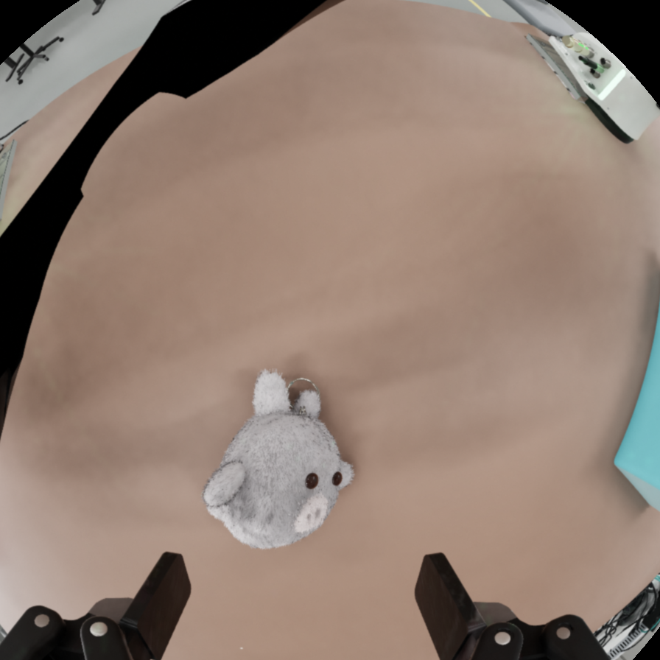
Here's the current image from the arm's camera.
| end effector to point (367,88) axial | 13.0 cm |
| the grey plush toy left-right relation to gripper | left |
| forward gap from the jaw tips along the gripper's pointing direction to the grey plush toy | 4.7 cm |
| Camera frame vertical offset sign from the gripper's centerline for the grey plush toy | up |
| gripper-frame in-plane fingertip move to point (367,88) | right 6.0 cm; up 33.9 cm |
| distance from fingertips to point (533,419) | 23.8 cm |
